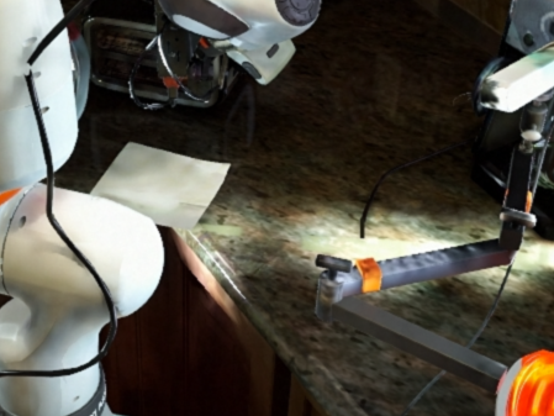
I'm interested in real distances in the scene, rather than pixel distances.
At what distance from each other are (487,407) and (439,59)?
729 millimetres

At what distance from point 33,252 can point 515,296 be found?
0.664 meters

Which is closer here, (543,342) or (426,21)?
(543,342)

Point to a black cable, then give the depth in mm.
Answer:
(370,200), 1490 mm

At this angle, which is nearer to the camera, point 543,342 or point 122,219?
point 122,219

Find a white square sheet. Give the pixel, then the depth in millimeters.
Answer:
(174,187), 1497 millimeters

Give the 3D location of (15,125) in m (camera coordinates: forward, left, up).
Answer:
(0.858, 0.208, 0.066)

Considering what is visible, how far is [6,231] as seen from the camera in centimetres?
96.3

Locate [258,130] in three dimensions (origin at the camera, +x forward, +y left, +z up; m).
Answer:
(1.611, 0.028, 0.116)

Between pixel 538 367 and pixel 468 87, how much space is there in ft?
2.207

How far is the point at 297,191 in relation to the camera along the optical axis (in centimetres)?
150.5

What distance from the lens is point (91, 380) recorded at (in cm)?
110.8

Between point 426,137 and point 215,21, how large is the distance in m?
0.507

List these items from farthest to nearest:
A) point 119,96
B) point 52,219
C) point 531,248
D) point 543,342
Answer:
point 119,96
point 531,248
point 543,342
point 52,219

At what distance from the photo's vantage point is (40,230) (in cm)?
95.8

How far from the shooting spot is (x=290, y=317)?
4.330 feet

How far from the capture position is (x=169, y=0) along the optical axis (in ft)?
3.969

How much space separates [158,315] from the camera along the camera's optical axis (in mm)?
1653

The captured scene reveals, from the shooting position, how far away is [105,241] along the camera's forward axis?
952mm
